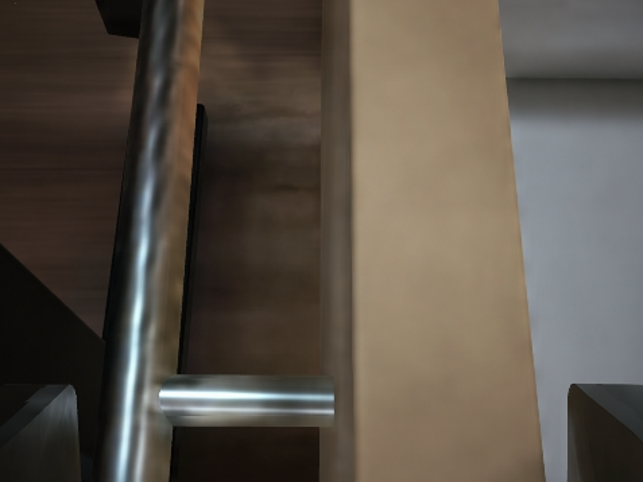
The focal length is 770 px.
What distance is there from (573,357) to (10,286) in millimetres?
238

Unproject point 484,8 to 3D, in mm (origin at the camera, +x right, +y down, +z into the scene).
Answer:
(19, -27, 90)

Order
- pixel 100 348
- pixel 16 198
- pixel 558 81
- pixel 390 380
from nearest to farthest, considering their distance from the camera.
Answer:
1. pixel 390 380
2. pixel 558 81
3. pixel 100 348
4. pixel 16 198

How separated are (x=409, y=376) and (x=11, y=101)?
91.1 cm

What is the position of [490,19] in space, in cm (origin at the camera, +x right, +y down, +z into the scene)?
(2.0, -2.6, 9.0)

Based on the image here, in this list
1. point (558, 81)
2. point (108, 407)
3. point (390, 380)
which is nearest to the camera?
point (390, 380)

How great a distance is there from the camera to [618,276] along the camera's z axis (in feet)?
1.086

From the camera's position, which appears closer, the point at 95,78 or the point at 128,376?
the point at 128,376

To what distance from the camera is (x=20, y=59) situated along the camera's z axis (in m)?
0.910

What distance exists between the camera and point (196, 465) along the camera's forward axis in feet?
2.427

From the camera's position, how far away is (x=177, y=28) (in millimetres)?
146

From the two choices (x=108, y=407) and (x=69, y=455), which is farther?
(x=108, y=407)

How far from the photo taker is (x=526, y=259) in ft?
1.094

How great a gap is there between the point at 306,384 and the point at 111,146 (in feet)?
2.599

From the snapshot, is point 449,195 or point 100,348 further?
point 100,348

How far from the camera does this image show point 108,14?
0.787 ft

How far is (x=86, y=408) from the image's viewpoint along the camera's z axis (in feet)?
1.417

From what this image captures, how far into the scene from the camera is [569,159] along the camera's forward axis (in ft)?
1.155

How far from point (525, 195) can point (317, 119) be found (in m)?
0.558

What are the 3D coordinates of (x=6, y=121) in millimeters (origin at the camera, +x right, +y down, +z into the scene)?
(-361, -137, 879)

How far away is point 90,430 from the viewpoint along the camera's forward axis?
0.440 meters

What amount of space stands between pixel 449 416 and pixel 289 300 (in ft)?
2.399

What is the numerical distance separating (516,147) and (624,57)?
6.4 centimetres
